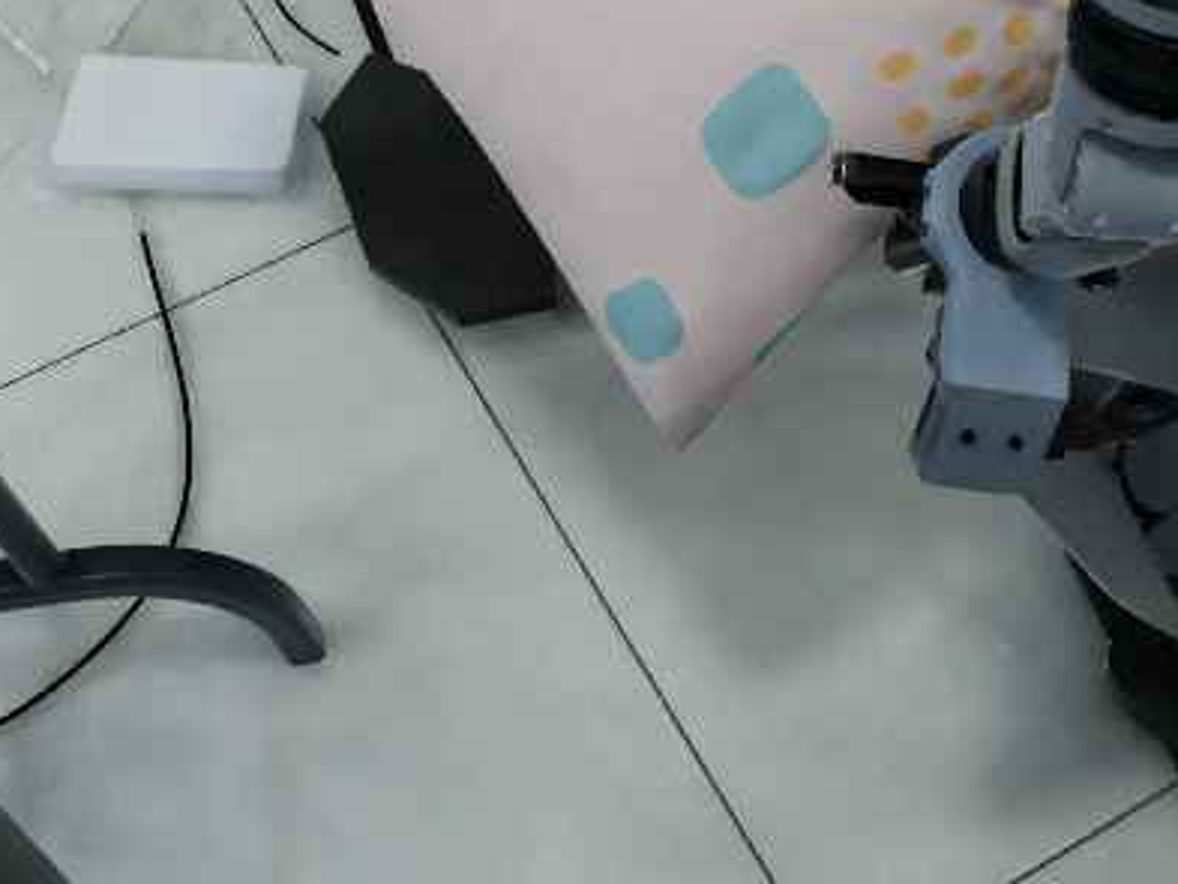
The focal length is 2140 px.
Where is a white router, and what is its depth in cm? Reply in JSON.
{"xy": [172, 136], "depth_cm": 145.0}
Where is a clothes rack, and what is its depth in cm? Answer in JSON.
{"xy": [1, 516], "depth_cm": 108.1}
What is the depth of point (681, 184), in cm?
88.1
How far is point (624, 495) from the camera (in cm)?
132.9
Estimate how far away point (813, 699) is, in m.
1.252
